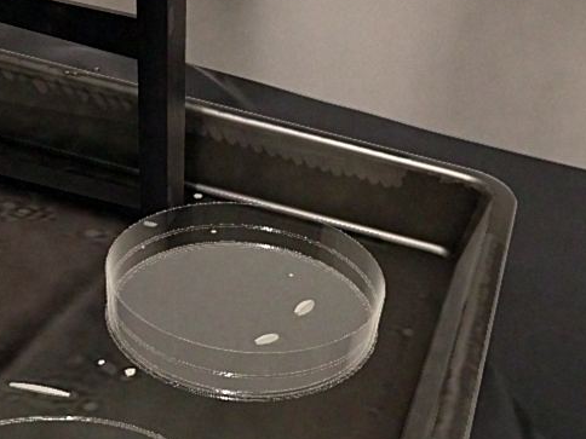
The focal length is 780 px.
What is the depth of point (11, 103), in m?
0.329
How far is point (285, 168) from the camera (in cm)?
32.4
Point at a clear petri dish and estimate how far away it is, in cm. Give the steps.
Location: (220, 315)
Endpoints: (107, 293), (381, 310)
Size in pixels = √((381 − 107)² + (310 − 293)²) = 275 px
Real size ≈ 9.1 cm
Depth = focal length × real size / size in pixels = 780 × 9.1 / 275 = 25.8 cm
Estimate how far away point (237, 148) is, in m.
0.323
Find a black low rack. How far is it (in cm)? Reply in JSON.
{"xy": [162, 113], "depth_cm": 27.8}
